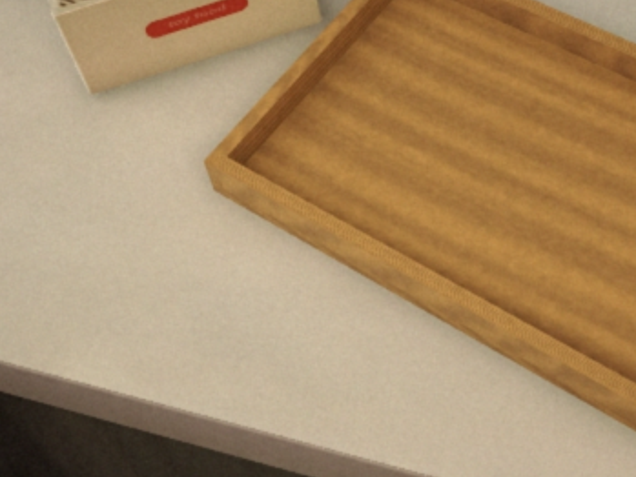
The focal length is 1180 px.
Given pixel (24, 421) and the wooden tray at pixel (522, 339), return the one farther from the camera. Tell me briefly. Pixel (24, 421), I'd say.
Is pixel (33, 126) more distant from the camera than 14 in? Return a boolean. true
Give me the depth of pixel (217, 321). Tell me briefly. Maybe 21.8 in.
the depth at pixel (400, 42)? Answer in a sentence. It's about 24.4 in away.
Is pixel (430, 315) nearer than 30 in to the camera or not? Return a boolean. true
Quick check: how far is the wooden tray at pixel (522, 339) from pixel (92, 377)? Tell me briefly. roughly 7.8 in
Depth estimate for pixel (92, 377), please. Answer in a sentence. The camera is 21.5 in from pixel (92, 377).
